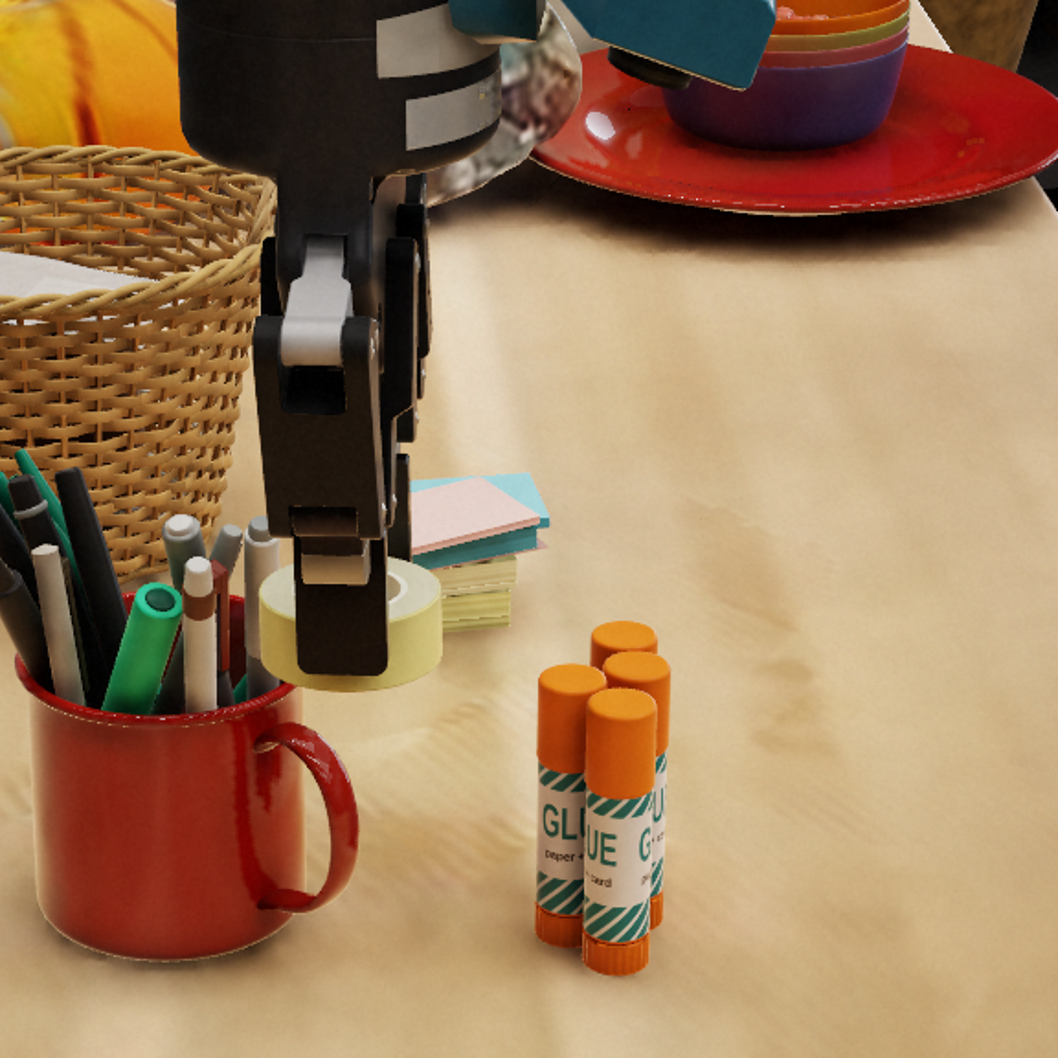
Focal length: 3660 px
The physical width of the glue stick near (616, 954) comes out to 0.018 metres.
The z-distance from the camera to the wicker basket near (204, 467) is 1.281 metres.
